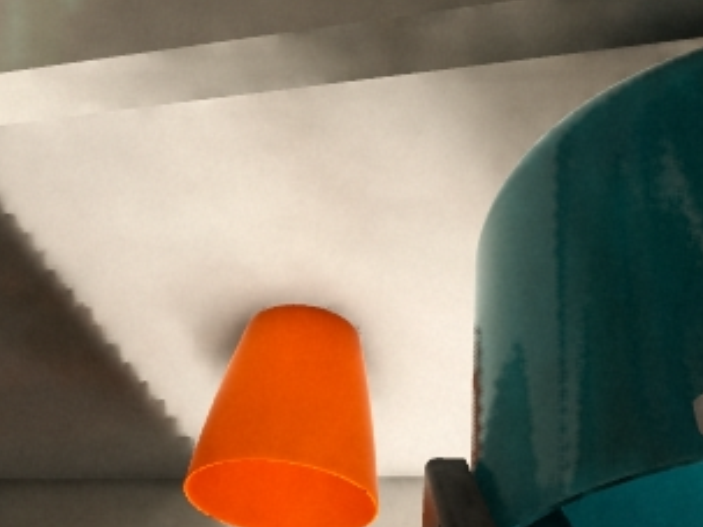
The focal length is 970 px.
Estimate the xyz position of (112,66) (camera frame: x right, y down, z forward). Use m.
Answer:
(-0.045, -0.037, 0.182)

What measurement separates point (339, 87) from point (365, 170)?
3.9 centimetres

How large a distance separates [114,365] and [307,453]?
152mm

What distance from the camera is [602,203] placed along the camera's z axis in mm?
152

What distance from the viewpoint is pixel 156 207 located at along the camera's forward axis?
1.198 feet

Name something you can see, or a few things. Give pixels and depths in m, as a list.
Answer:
- orange cup [302, 384]: 0.375 m

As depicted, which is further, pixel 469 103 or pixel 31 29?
pixel 469 103

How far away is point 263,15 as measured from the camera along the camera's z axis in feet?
0.581

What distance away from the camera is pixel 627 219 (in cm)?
14.6

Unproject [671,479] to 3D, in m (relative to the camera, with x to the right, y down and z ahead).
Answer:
(0.073, 0.049, 0.222)

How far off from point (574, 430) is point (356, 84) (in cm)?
19.3

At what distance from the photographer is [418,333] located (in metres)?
0.419

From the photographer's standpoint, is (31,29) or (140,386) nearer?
(31,29)

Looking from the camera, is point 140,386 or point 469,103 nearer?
point 469,103

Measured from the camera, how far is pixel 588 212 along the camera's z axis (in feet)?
0.503

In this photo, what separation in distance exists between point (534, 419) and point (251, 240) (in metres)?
0.245

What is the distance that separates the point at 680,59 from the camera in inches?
6.32

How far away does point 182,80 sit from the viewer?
0.184 meters
